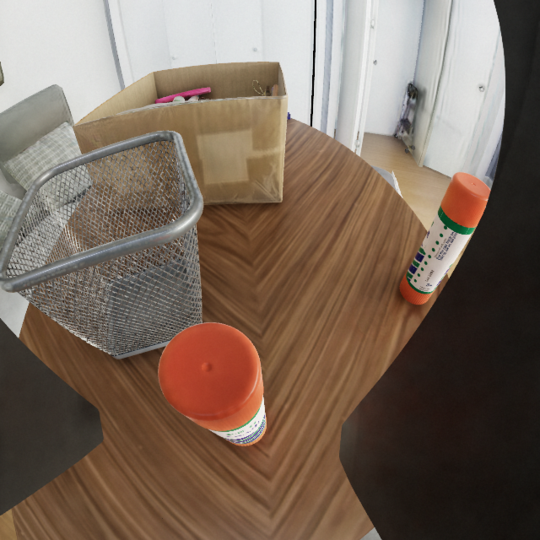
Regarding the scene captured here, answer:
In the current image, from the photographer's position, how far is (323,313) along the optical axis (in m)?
0.19

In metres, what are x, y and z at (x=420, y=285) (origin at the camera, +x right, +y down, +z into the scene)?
(0.108, 0.011, 0.181)

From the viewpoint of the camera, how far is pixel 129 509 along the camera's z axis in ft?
0.35

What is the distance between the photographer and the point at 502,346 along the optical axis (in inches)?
0.77

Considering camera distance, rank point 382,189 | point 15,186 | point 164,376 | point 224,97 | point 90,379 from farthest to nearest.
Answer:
point 15,186, point 224,97, point 382,189, point 90,379, point 164,376

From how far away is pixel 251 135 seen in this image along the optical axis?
21.6cm

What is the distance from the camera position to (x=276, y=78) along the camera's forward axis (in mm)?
361

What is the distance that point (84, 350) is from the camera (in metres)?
0.17

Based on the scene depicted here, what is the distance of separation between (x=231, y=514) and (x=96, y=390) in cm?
11.8

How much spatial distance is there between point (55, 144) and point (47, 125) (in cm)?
30.2

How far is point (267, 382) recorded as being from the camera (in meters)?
0.16

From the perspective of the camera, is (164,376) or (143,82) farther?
(143,82)

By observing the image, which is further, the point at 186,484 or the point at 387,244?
the point at 387,244

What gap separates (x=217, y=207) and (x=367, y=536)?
699 millimetres

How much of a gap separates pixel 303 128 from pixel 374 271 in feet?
0.95

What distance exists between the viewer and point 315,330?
0.19 m

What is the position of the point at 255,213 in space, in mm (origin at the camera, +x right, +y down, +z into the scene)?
(-14, -53, 264)

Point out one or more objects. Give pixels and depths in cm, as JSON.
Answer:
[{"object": "grey mesh pen holder", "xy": [139, 307], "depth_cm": 19.4}]
